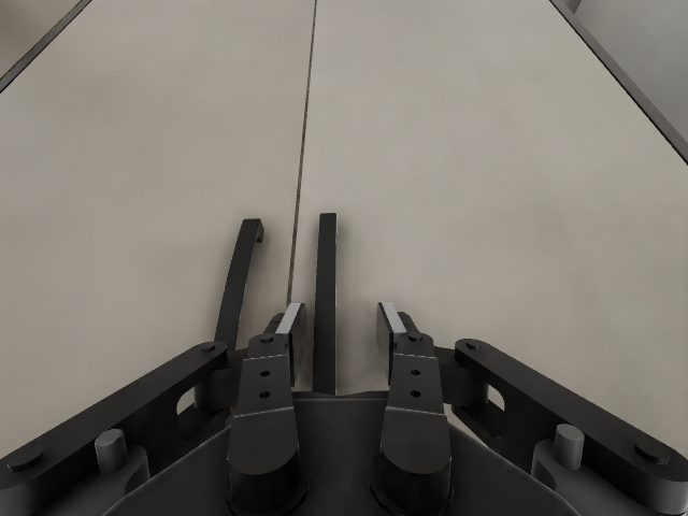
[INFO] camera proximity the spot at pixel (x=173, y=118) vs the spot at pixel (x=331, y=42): the spot at pixel (x=173, y=118)
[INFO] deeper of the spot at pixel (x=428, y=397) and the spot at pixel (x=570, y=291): the spot at pixel (x=570, y=291)
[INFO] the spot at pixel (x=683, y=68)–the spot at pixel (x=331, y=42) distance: 46.4 centimetres
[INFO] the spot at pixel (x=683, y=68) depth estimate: 41.9 centimetres
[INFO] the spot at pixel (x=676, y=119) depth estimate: 42.8 centimetres
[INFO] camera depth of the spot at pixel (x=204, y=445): 6.7 centimetres
